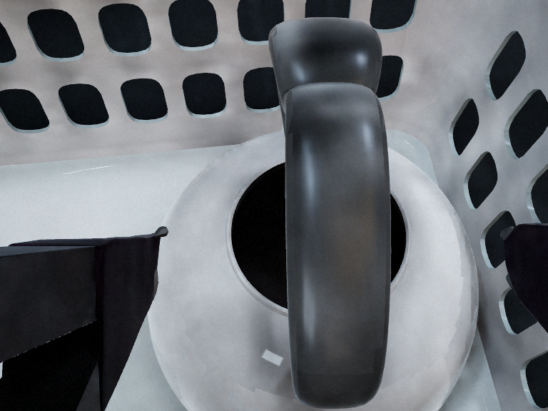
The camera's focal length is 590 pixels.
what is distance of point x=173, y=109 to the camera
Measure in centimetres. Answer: It's 24.8 centimetres away.
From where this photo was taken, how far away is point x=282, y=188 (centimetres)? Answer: Estimated at 24.6 centimetres.
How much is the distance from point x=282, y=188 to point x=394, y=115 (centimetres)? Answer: Around 6.5 centimetres, point to point.
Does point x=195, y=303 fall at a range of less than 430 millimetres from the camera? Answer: Yes
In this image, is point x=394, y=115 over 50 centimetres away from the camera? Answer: No
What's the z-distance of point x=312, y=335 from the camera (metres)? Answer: The camera is 0.127 metres from point x=312, y=335.
